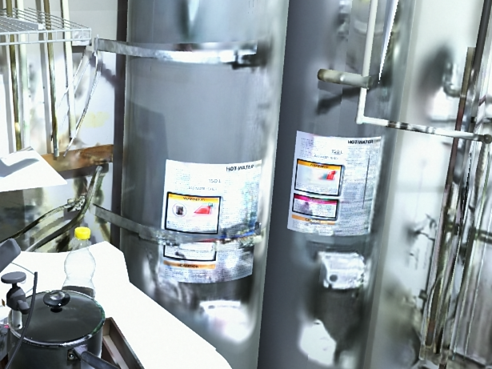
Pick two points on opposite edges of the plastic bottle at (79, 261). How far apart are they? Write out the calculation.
True span ≈ 7.3 cm
Endpoints: (64, 260), (95, 263)
Span in the image = √((95 - 64)² + (263 - 260)²) = 31 px
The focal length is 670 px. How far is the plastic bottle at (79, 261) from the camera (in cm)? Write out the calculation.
Depth = focal length × true span / span in the image = 670 × 7.3 / 31 = 157.8 cm
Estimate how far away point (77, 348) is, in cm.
125.0
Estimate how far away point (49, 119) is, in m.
2.113
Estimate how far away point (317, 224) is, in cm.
231.4
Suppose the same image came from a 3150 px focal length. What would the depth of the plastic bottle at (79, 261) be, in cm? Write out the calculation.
Depth = focal length × true span / span in the image = 3150 × 7.3 / 31 = 741.8 cm
